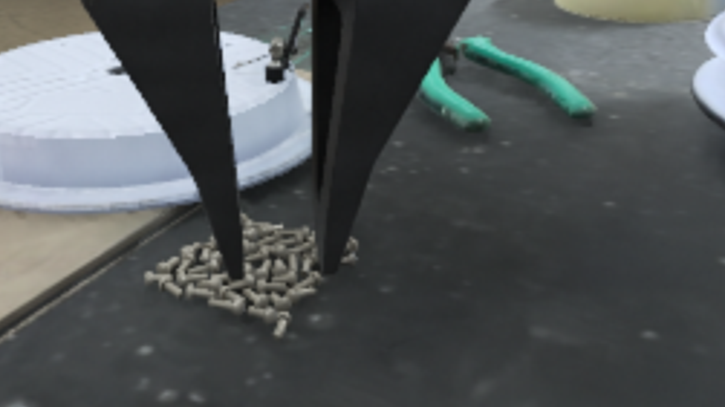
**Point (492, 59) vs point (648, 200): how much deeper into the scene is the first?**
approximately 11.0 cm

**farther from camera: point (590, 344) or the green handled pliers at (582, 105)?**
the green handled pliers at (582, 105)

**Roughly how far is point (590, 344) from the green handled pliers at (582, 105) in the actual scene?**
approximately 16.7 cm

**Which has the larger distance to the camera, point (454, 180) or point (140, 313)?**
point (454, 180)

